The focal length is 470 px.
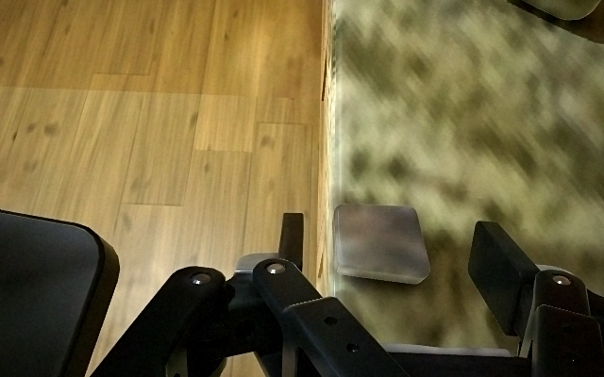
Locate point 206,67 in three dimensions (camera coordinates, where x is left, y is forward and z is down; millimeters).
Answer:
(266, 1300, -337)

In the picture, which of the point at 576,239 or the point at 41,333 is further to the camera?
the point at 576,239

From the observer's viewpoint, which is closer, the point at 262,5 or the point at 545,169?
the point at 545,169

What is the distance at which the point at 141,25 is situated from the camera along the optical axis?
1.360 m

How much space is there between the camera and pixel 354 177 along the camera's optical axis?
0.702ft

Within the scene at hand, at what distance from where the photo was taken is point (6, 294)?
0.549ft

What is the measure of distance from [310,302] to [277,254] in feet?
0.115

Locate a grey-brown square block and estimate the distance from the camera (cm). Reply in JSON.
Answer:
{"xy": [362, 243], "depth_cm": 18.5}

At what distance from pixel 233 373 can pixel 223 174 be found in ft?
1.519

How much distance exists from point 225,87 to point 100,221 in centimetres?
47.5

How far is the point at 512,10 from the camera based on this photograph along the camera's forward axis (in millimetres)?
259

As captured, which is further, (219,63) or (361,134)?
(219,63)

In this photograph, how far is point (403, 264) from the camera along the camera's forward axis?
0.597ft

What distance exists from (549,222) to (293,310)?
0.509 ft

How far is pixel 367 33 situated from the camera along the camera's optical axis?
0.822 feet

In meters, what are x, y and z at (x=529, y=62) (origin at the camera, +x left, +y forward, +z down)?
(-0.119, 0.244, -0.066)

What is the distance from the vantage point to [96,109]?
1.236m

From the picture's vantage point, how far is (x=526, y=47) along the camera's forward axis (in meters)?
0.248
